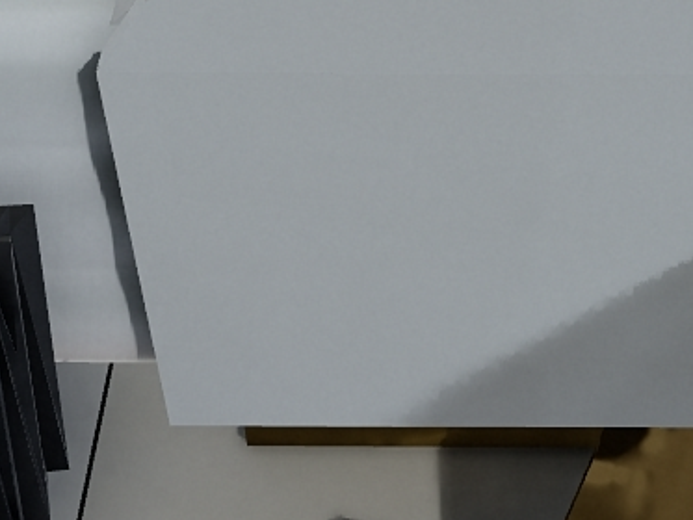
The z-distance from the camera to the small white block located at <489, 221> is 12.2 cm.
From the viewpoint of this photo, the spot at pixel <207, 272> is 12.9 cm away.
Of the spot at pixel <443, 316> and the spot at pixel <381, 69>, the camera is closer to the spot at pixel <381, 69>.
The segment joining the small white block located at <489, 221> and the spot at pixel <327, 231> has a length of 1.5 cm.
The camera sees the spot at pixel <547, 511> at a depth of 77.5 cm.
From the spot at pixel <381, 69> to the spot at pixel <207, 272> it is 3.0 cm.
